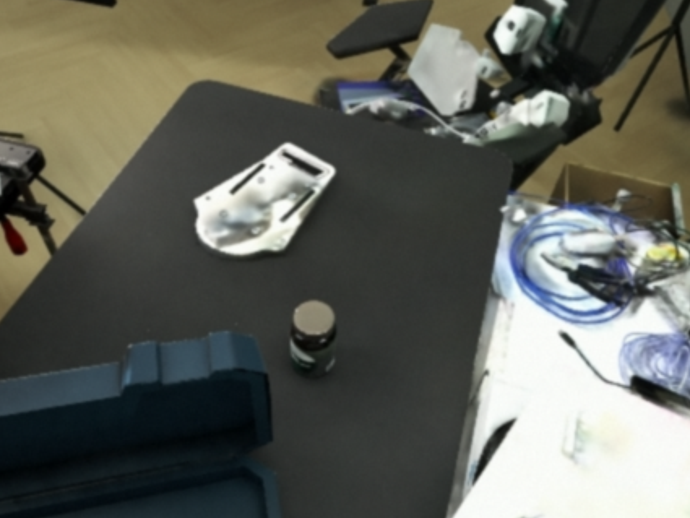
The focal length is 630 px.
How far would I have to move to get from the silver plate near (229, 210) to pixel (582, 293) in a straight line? About 24.6 inches
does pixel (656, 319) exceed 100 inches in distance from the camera No
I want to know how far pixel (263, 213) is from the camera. About 42.4 inches
